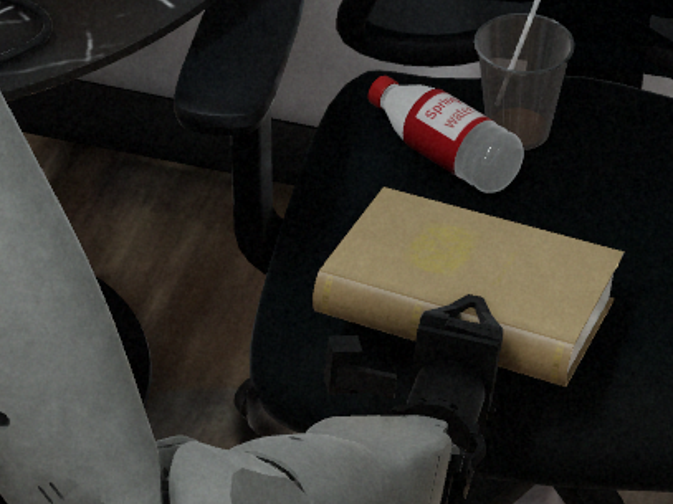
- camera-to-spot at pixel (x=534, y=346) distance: 181 centimeters
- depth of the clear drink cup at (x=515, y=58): 211 centimeters
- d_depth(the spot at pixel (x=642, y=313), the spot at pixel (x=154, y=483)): 78 centimeters
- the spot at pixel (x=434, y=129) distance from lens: 209 centimeters
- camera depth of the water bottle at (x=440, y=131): 208 centimeters
